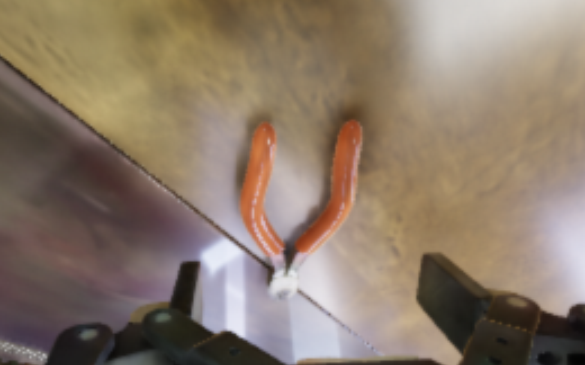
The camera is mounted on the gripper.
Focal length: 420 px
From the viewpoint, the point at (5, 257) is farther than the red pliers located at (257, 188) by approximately 33 millimeters.
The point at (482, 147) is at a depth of 182 millimeters.
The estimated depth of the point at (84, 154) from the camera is 155 millimeters.
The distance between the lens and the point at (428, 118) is 166 millimeters.
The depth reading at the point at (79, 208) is 177 millimeters.
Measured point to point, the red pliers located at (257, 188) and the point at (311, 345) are 212 millimeters apart.
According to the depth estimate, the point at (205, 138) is 157 millimeters from the camera.
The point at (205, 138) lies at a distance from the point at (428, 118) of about 83 millimeters.
